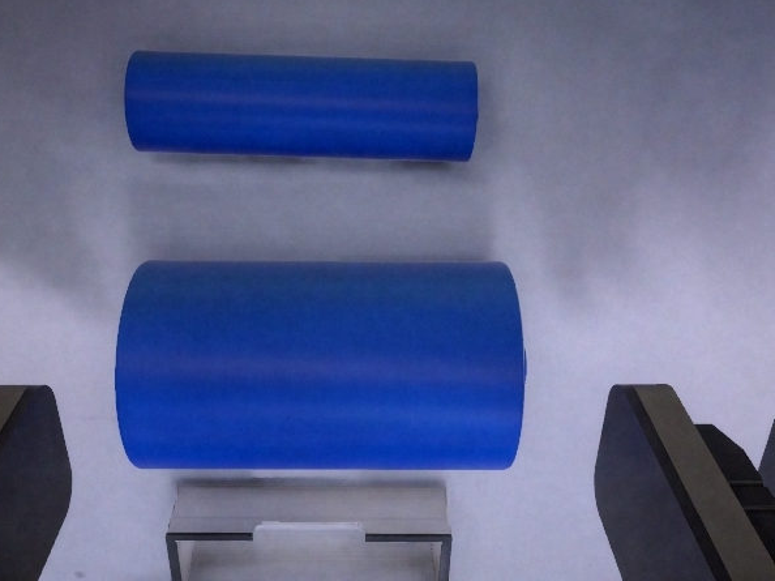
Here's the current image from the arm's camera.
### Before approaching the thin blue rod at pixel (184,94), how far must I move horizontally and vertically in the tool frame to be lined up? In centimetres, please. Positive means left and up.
[+2.0, +4.3]

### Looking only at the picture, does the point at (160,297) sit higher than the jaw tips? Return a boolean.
true

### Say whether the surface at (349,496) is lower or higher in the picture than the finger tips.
lower

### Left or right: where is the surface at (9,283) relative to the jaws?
left

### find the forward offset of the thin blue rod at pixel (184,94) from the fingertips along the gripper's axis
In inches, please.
0.7

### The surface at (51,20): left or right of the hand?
left

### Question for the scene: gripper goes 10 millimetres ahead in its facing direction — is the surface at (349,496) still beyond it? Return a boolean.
true

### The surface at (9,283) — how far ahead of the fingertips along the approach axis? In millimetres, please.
32

